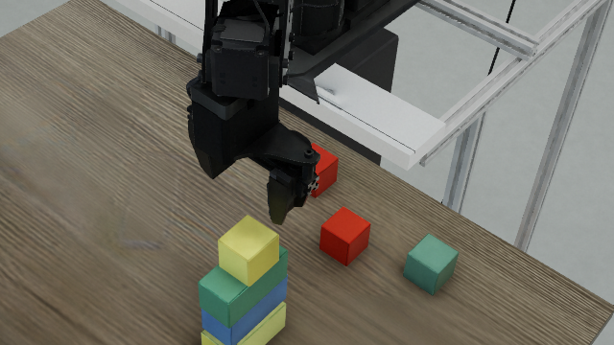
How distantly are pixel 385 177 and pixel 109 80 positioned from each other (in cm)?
28.7

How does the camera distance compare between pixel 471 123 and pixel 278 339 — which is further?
pixel 471 123

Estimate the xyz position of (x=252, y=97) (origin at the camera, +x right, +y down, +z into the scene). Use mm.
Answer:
(-29, -40, 486)

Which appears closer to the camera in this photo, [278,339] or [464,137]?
[278,339]

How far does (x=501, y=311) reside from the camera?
2.326ft

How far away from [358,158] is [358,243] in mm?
118

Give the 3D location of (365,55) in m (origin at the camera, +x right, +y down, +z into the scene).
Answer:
(0.085, -0.172, 1.327)

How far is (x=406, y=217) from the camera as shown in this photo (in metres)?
0.774

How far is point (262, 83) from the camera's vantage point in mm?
478

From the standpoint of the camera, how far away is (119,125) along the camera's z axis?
0.837 meters

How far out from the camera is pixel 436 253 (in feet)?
2.324

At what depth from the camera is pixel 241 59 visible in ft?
1.535

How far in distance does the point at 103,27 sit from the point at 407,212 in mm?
385

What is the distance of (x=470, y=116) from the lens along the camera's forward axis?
920mm

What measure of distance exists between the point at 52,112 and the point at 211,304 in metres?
0.324

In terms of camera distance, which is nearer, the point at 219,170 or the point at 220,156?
the point at 220,156

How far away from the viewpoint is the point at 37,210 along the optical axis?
760 mm
